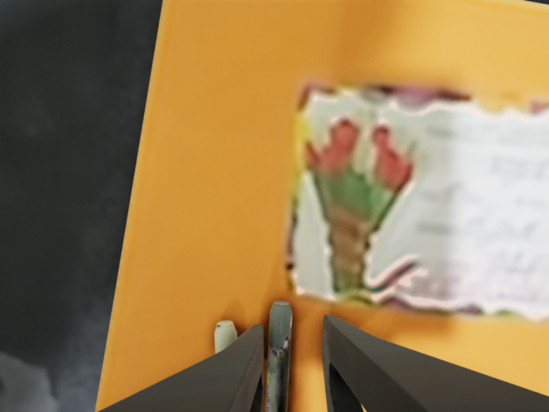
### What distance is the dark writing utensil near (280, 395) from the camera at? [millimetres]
The dark writing utensil near (280, 395) sits about 121 mm away.

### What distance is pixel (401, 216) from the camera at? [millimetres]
Pixel (401, 216) sits about 124 mm away.

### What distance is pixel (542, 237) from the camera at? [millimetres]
Pixel (542, 237) sits about 124 mm away.

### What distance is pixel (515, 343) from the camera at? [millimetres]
Pixel (515, 343) sits about 126 mm away.

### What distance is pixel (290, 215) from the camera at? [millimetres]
Pixel (290, 215) sits about 124 mm away.

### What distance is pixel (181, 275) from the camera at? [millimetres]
Pixel (181, 275) sits about 126 mm away.

